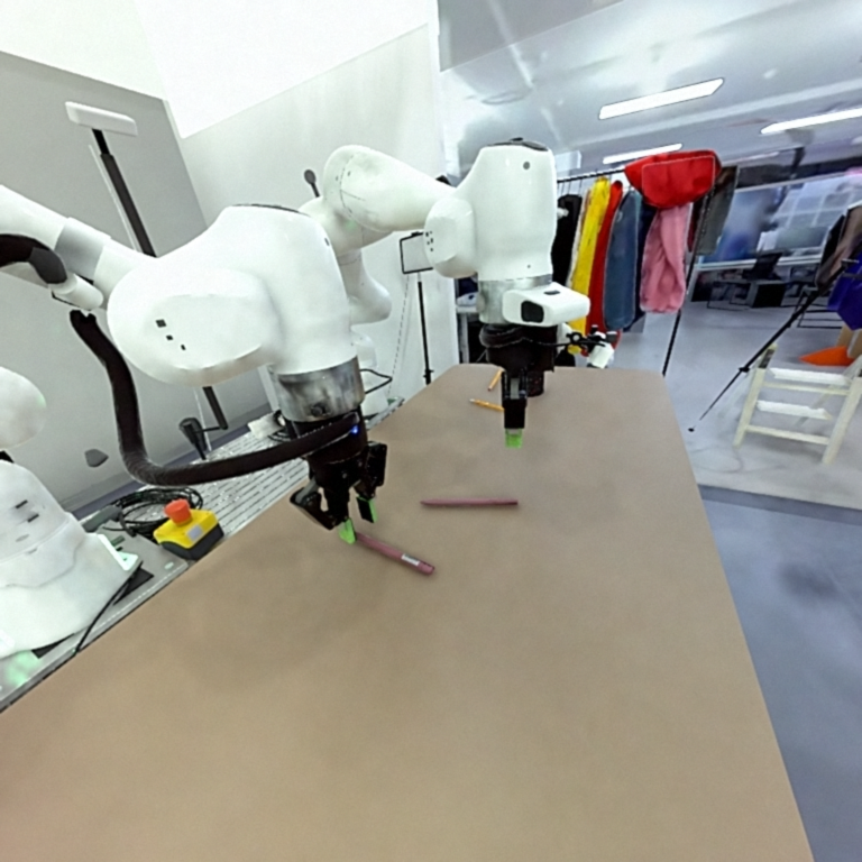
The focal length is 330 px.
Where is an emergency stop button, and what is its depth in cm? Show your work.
Position in the image: (195, 539)
Edge pixels: (167, 522), (215, 543)
Size in the image = sqrt((215 - 167)**2 + (543 - 522)**2) = 52 px
Physical size ~ 9.8 cm
Depth = focal length * physical size / size in the image = 330 * 9.8 / 52 = 62.2 cm
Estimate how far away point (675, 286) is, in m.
1.576
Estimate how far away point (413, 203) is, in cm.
54.0
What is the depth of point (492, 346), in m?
0.422
